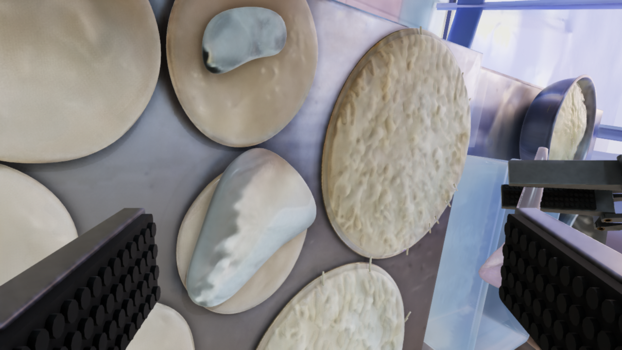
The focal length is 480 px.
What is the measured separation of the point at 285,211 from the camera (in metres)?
0.462

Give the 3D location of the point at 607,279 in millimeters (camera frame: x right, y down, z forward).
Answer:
(43, 15, 70)

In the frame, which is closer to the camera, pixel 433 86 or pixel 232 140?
pixel 232 140

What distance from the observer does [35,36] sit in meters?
0.293

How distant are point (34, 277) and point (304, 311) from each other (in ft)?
1.580

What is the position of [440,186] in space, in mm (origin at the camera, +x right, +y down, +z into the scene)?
(179, 16, 672)

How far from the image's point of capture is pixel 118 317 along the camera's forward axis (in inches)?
3.27

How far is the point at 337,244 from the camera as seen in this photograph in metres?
0.568

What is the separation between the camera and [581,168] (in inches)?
14.84

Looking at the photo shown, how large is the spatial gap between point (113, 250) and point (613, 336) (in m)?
0.078

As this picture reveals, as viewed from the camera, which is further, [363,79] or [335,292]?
[335,292]

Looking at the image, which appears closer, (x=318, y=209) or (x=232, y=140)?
(x=232, y=140)

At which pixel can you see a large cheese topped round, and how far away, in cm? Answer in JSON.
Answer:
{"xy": [375, 121], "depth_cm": 54.0}

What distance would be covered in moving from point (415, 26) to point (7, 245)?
5.837 ft

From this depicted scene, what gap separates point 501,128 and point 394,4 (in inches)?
36.85

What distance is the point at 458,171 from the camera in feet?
2.275

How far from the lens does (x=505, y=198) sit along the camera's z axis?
1.391ft

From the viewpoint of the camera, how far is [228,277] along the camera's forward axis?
42.9 centimetres
